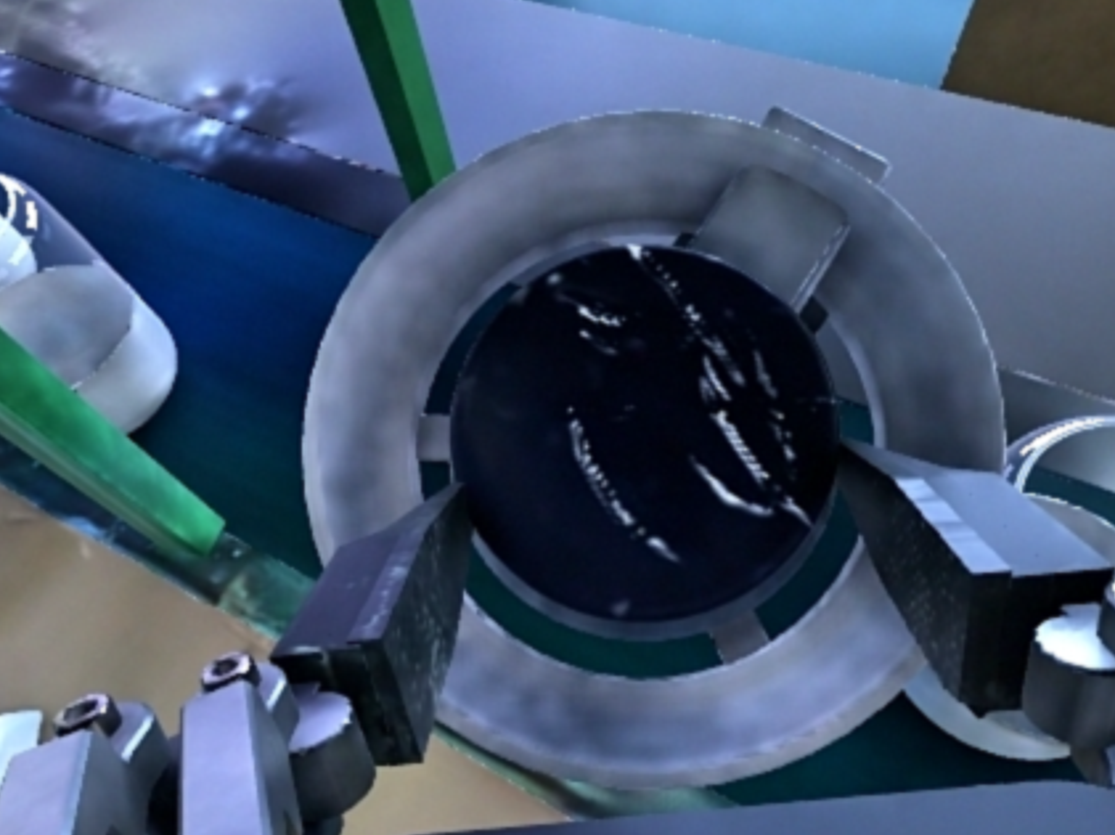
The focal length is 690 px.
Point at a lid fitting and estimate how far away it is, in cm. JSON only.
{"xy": [613, 409], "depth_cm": 13.0}
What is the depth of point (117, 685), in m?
0.53
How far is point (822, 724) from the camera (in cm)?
11.8
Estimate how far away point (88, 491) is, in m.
0.50
